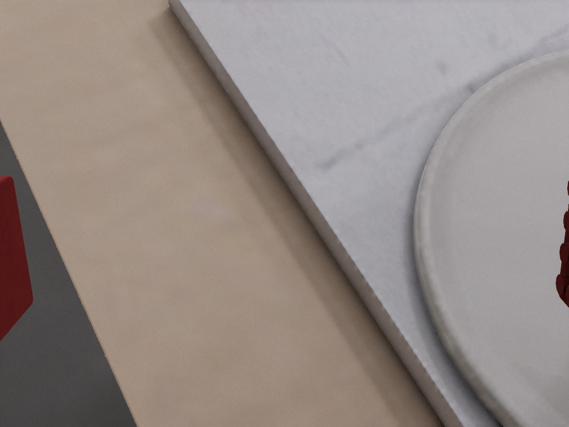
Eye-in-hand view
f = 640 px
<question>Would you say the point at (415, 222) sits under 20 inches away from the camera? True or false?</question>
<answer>True</answer>
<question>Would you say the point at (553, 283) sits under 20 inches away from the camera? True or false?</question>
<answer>True</answer>
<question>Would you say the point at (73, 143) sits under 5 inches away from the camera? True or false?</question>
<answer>False</answer>
